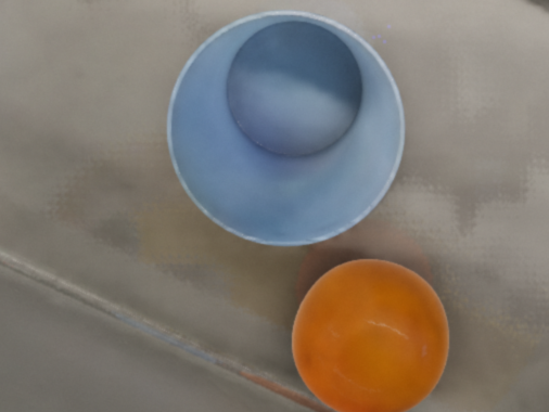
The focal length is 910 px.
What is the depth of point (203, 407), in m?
0.251
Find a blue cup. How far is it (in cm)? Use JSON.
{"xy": [302, 120], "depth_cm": 25.0}
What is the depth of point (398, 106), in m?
0.183
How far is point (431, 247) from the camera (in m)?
0.259
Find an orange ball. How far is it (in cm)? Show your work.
Pixel: (368, 359)
Opposite edges: (296, 314), (445, 364)
Apparent size = √((445 - 296)² + (364 - 314)²) = 157 px
Physical size ≈ 4.0 cm
Distance = focal length × physical size / apparent size = 910 × 4.0 / 157 = 23.2 cm
